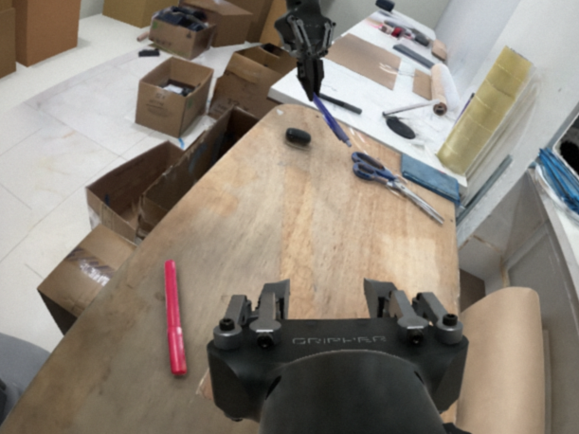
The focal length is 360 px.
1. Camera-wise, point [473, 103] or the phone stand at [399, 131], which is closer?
point [473, 103]
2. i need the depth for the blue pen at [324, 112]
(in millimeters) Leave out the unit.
472
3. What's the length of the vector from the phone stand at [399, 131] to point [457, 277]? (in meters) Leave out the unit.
0.449
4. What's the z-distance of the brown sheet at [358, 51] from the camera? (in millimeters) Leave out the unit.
1316
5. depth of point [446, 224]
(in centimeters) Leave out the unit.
66.8
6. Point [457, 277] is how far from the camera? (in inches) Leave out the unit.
22.3
